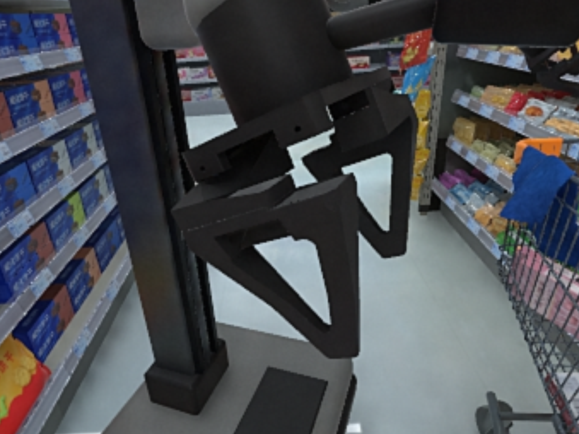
Q: Now find how far the point at x=214, y=50 is from the point at x=502, y=318.
[1] 1547 mm
[2] 890 mm
[3] 2691 mm
A: 1
Q: Quick one: how much further out is the gray wire shopping cart @ x=491, y=431 than the point at x=321, y=163?
[1] 406 mm
[2] 776 mm
A: 2
Q: Compared with the point at x=502, y=318, is the point at x=349, y=375 closer to the camera?
[1] Yes
[2] No
A: 1
Q: What depth would a depth sensor at the camera report for the point at x=147, y=4?
[1] 260 mm
[2] 1088 mm
[3] 531 mm
A: 3
